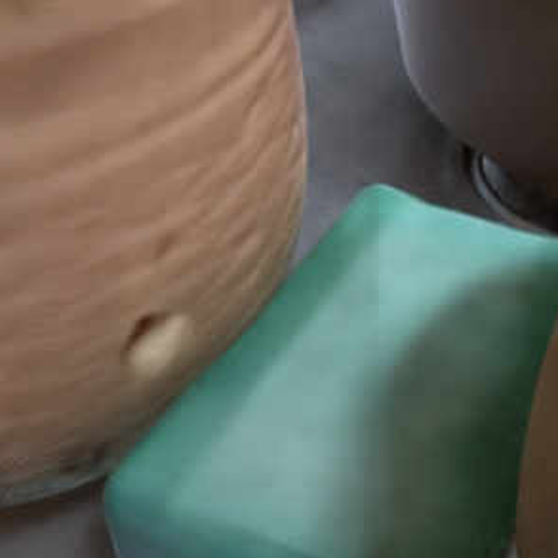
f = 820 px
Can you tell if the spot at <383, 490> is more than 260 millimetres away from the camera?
No
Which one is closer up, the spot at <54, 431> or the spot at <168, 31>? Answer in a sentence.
Between the spot at <168, 31> and the spot at <54, 431>, the nearer to the camera turns out to be the spot at <168, 31>.
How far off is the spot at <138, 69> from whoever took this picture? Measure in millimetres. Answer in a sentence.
In camera coordinates, the spot at <138, 69> has a depth of 98 millimetres.
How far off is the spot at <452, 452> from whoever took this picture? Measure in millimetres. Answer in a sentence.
The camera sees the spot at <452, 452> at a depth of 120 millimetres.
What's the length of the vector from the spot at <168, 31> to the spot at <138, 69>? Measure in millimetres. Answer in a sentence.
The real-world distance between the spot at <168, 31> and the spot at <138, 69> is approximately 6 millimetres.
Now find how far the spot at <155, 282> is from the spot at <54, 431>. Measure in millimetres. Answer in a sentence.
The estimated distance from the spot at <155, 282> to the spot at <54, 431> is 26 millimetres.
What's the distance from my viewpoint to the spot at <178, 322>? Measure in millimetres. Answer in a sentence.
The range from the camera to the spot at <178, 322> is 122 millimetres.
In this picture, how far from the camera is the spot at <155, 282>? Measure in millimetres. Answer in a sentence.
The z-distance from the camera to the spot at <155, 282> is 114 millimetres.
